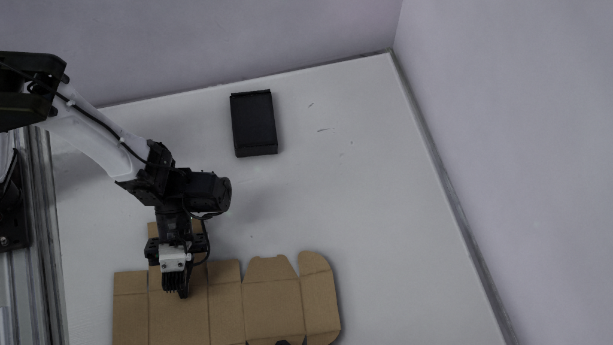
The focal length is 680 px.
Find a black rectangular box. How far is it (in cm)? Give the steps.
Position in the image: (248, 137)
Edges: (231, 126), (274, 121)
Apparent size = √((274 - 231)² + (126 - 121)²) = 43 px
True size ≈ 8.4 cm
Distance = focal length · true size / apparent size = 680 · 8.4 / 43 = 132.8 cm
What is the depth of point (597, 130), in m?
0.794
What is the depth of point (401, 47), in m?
1.404
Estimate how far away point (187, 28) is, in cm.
123.7
